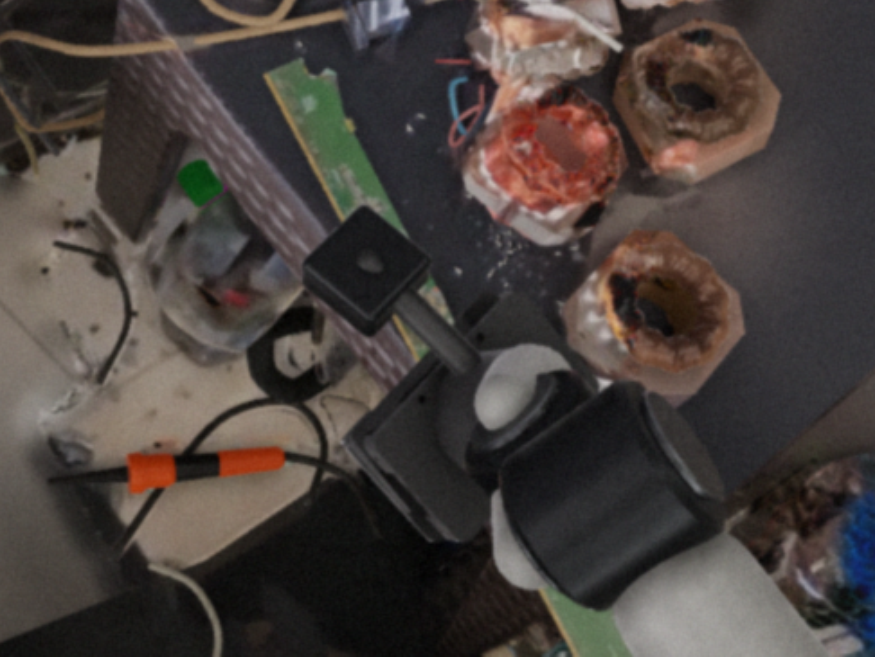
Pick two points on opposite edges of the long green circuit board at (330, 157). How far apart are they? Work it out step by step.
Physical size ~ 3.4 cm
Endpoints: (313, 167), (359, 142)
Apparent size = sqrt((359 - 313)**2 + (167 - 142)**2) = 52 px
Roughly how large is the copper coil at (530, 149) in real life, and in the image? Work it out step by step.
Physical size ~ 9.4 cm
Endpoints: (478, 117), (608, 199)
Apparent size = sqrt((608 - 478)**2 + (199 - 117)**2) = 154 px
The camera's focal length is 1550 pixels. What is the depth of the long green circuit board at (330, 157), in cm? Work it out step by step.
Depth = focal length * physical size / apparent size = 1550 * 3.4 / 52 = 101.3 cm
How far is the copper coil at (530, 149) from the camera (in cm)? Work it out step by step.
Depth = focal length * physical size / apparent size = 1550 * 9.4 / 154 = 94.6 cm
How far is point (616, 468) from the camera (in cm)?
51.0
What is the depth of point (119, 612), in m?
1.230
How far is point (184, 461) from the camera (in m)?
1.252
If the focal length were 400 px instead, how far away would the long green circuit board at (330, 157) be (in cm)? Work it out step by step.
Depth = focal length * physical size / apparent size = 400 * 3.4 / 52 = 26.2 cm
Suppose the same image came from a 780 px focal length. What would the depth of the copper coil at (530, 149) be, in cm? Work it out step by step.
Depth = focal length * physical size / apparent size = 780 * 9.4 / 154 = 47.6 cm
